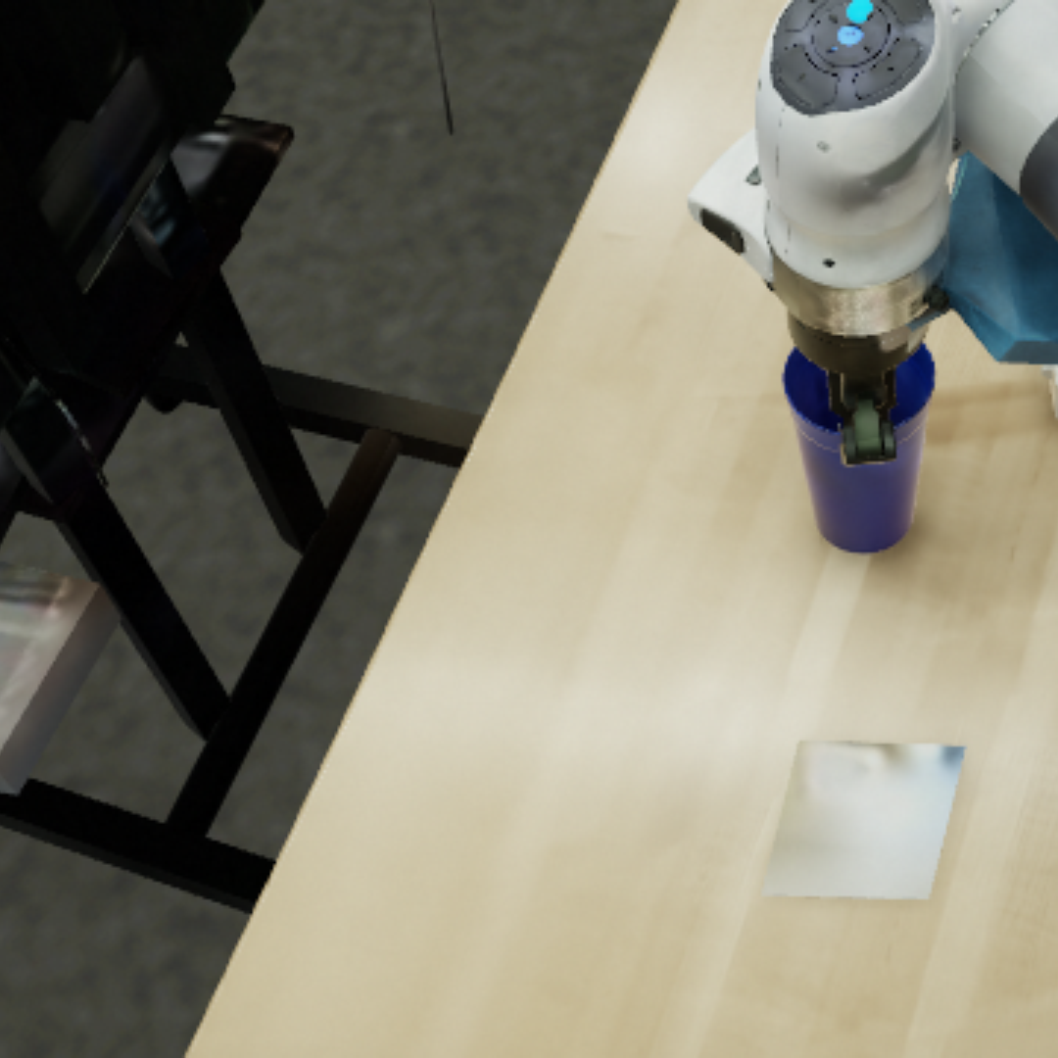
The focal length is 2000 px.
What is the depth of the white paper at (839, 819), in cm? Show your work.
Actual span: about 9.7 cm
Edge pixels: (779, 817), (945, 823)
Apparent span = sqrt((945 - 779)^2 + (823 - 817)^2) = 166 px
Distance = focal length * actual span / apparent span = 2000 * 9.7 / 166 = 116.9 cm
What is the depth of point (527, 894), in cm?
120.6
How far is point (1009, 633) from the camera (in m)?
1.24
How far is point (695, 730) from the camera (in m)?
1.24
